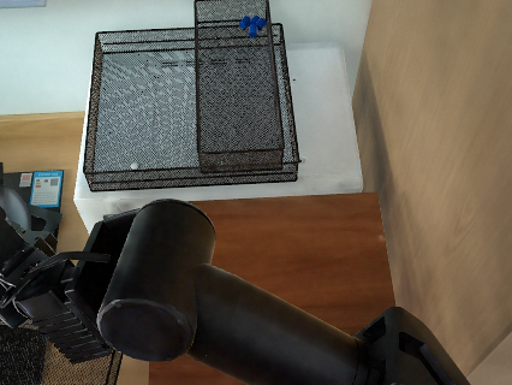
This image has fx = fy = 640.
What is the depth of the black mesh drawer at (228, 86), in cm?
97.6
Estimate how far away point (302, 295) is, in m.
0.78
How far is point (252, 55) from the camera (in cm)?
98.2
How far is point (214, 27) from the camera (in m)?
1.02
